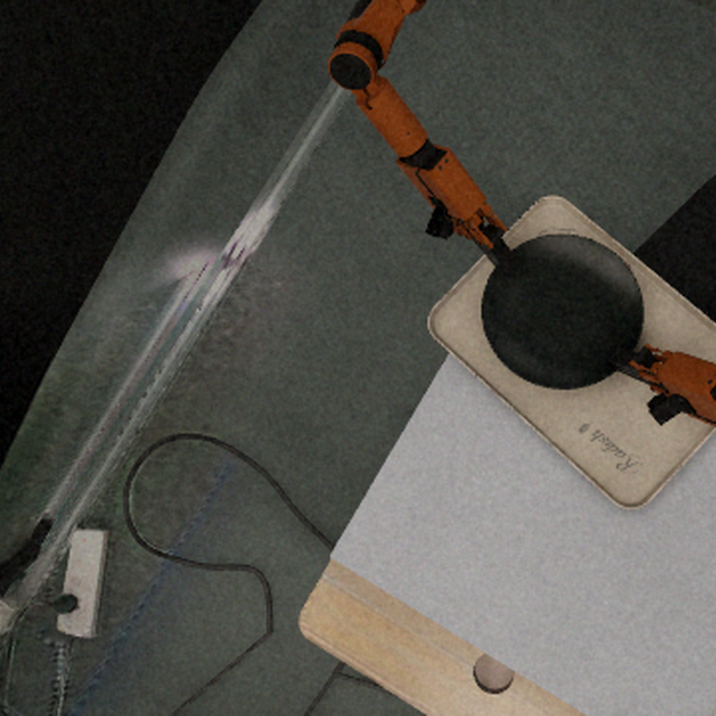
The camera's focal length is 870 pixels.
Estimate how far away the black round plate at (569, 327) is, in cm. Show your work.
Physical size ≈ 20.8 cm
Edges: (481, 312), (643, 312)
Size in pixels = 643 - 481 = 162 px
Depth = focal length * physical size / size in pixels = 870 * 20.8 / 162 = 111.7 cm
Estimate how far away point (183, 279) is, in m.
1.883
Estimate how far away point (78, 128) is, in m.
1.500
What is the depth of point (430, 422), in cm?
114.8
